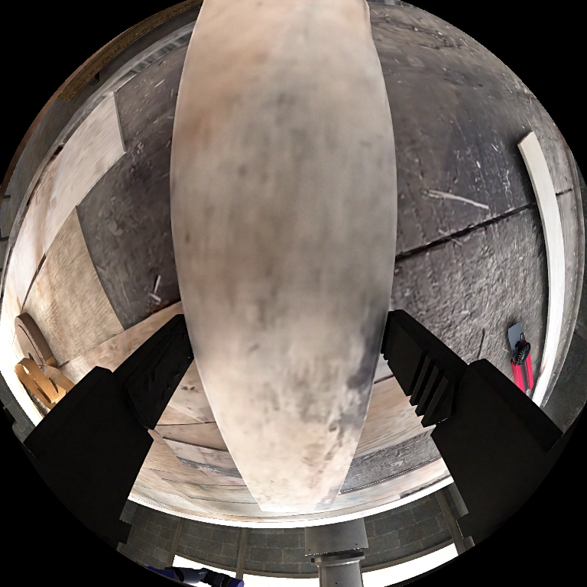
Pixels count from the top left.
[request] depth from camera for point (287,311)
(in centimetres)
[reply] Roughly 6.3 centimeters.
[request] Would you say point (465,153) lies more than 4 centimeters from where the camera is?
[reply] Yes.
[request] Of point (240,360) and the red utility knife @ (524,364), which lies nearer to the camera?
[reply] Point (240,360).
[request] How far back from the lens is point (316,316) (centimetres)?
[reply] Roughly 6.3 centimeters.
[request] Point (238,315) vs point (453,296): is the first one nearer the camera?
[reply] Yes.
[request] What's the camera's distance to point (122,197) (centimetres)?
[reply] Roughly 9.1 centimeters.
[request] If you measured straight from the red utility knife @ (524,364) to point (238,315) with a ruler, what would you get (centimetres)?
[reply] Roughly 27.7 centimeters.
